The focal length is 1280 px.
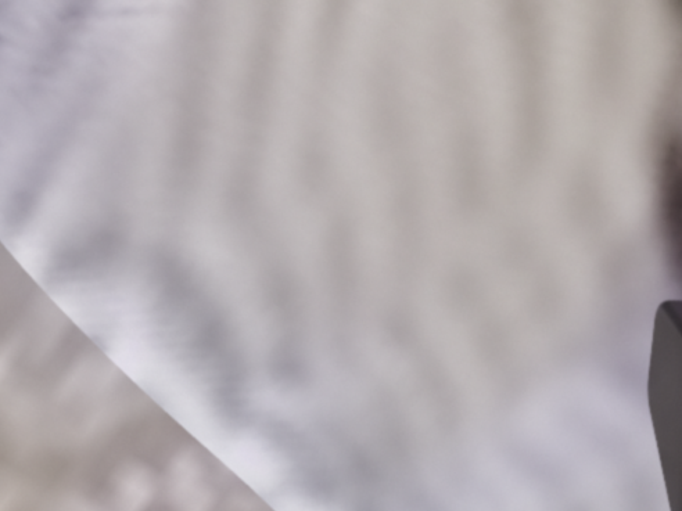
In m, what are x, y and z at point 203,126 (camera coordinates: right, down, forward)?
(-0.019, -0.018, 0.174)

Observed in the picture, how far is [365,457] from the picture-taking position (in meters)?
0.191

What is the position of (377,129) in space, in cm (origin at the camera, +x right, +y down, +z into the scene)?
(0.5, -1.8, 17.9)

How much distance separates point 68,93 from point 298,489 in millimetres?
67

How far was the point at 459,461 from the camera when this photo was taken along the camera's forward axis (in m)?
0.195

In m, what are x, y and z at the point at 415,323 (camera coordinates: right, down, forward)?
(0.011, 0.010, 0.186)

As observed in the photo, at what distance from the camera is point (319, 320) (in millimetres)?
182

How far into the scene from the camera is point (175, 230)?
17.4cm

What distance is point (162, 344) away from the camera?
17.7 cm

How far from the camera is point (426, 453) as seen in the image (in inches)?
7.61

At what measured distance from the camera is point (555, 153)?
18.6 cm

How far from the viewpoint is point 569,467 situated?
199 millimetres

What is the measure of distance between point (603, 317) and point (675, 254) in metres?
0.015

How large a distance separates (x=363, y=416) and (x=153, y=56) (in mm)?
61

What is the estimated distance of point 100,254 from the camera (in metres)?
0.171
